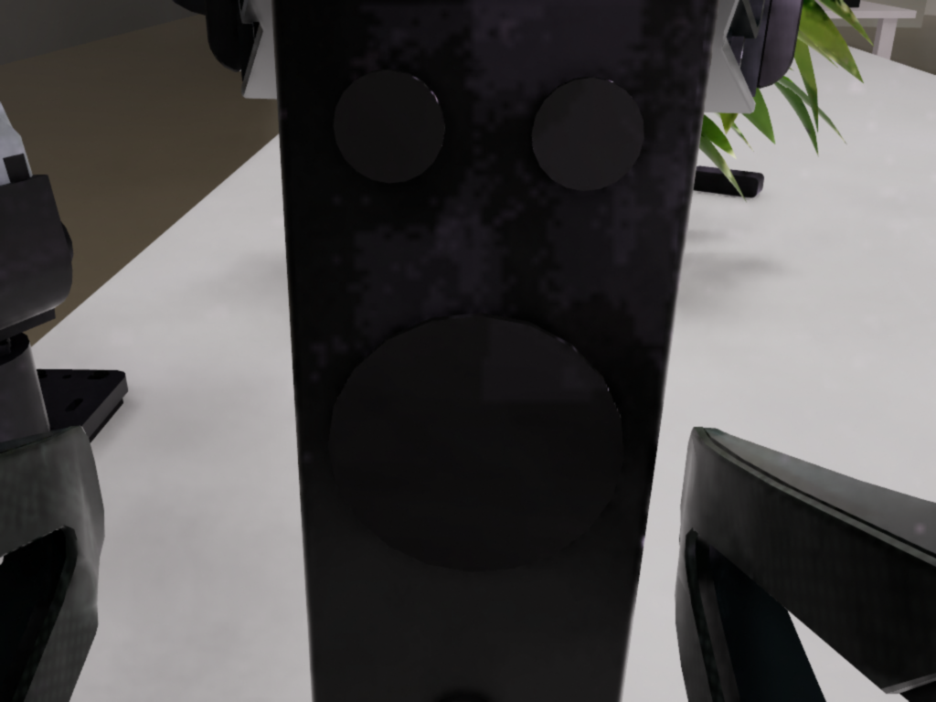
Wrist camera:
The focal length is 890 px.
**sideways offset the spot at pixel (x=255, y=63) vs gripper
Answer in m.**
0.019 m left.

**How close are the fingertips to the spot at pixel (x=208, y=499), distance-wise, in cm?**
About 37.2 cm.

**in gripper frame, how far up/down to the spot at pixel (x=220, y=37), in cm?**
4.0 cm up.

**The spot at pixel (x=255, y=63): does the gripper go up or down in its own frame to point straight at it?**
Up.

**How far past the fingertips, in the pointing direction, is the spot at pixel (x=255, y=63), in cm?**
About 3.9 cm.

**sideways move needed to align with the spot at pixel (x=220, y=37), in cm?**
3.4 cm left.

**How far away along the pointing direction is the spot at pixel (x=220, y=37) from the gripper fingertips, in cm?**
About 8.0 cm.

